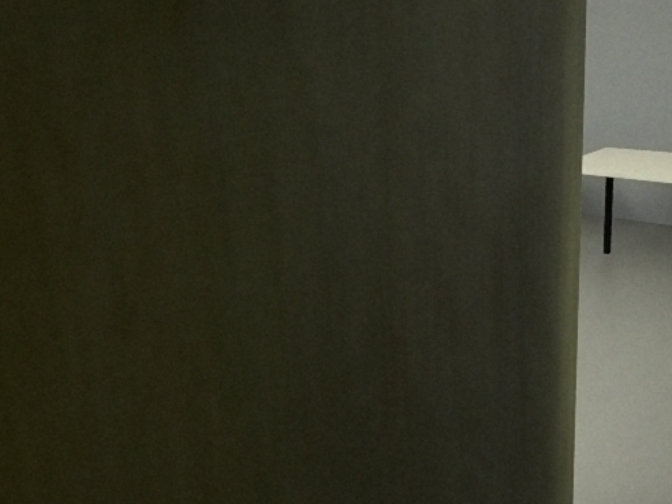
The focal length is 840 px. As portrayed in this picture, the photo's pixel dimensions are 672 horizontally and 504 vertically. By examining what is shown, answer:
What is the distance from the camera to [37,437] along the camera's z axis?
0.615ft

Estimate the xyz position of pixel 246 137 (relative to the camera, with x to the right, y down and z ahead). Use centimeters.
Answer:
(-2.2, -2.9, 21.8)

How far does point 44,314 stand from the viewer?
18.5cm

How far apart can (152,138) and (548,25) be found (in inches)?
7.26

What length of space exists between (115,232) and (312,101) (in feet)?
0.224

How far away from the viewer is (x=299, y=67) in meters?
0.228

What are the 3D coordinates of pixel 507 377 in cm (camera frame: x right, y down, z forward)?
(7.1, 5.2, 33.7)

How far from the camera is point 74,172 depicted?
18.5cm

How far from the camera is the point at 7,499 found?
7.26 inches

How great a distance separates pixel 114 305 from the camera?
0.645ft

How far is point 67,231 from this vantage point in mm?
186

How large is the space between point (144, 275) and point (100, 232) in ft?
0.051

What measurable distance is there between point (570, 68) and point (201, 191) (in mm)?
191

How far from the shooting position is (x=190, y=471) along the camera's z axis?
220mm

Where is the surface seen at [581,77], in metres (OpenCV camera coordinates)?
(0.103, -0.074, 0.346)

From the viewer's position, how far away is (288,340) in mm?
240

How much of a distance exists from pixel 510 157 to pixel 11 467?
0.665 feet
